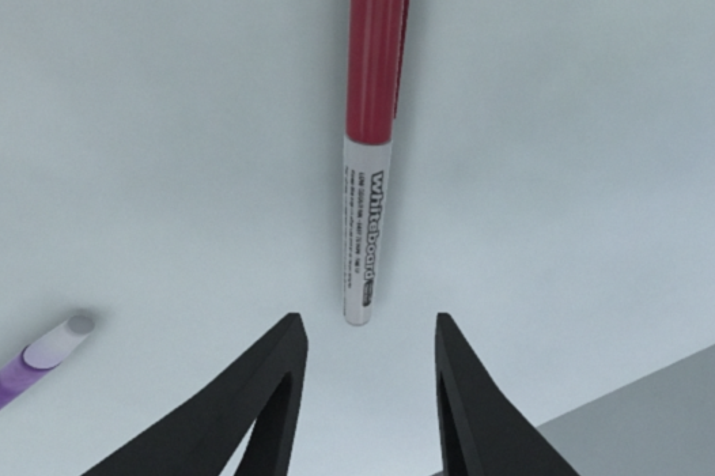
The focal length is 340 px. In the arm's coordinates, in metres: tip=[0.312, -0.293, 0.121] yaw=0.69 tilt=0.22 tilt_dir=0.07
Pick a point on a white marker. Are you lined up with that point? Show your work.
White marker: at (358, 215)
Where the gripper would land: (356, 217)
Offset right in the image ≈ 0.001 m
Offset up in the image ≈ 0.001 m
Image right, in the arm's axes = (cos(yaw), sin(yaw)) = (cos(0.69), sin(0.69)) = (0.771, 0.637)
Image up, in the arm's axes = (-sin(yaw), cos(yaw)) = (-0.637, 0.771)
Move = offset right * image right + offset up * image up = 0.001 * (0.771, 0.637) + 0.001 * (-0.637, 0.771) = (0.000, 0.001) m
New position = tip + move = (0.312, -0.293) + (0.000, 0.001) = (0.312, -0.292) m
Length of the move = sqrt(0.000^2 + 0.001^2) = 0.001 m
Lined up (within 0.02 m)? 0.001 < 0.02, so yes
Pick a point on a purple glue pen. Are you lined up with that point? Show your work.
Purple glue pen: at (3, 380)
Where the gripper would land: (356, 217)
Offset right in the image ≈ -0.182 m
Offset up in the image ≈ -0.076 m
Image right, in the arm's axes = (cos(yaw), sin(yaw)) = (cos(0.69), sin(0.69)) = (0.771, 0.637)
Image up, in the arm's axes = (-sin(yaw), cos(yaw)) = (-0.637, 0.771)
Move = offset right * image right + offset up * image up = -0.182 * (0.771, 0.637) + (-0.076) * (-0.637, 0.771) = (-0.092, -0.175) m
New position = tip + move = (0.312, -0.293) + (-0.092, -0.175) = (0.220, -0.468) m
Length of the move = sqrt((-0.092)^2 + (-0.175)^2) = 0.198 m
Lined up (within 0.02 m)? 0.198 >= 0.02, so no
